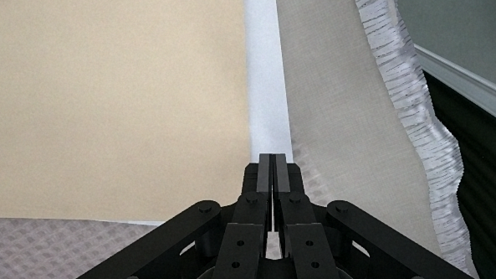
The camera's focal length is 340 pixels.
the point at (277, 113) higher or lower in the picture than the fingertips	higher
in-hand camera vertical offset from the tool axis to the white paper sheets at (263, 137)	0.7 centimeters up
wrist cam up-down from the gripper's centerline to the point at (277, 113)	2.3 centimeters up
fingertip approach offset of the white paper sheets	3.0 centimeters
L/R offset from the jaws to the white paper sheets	0.5 centimeters to the left
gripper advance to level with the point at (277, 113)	3.0 centimeters
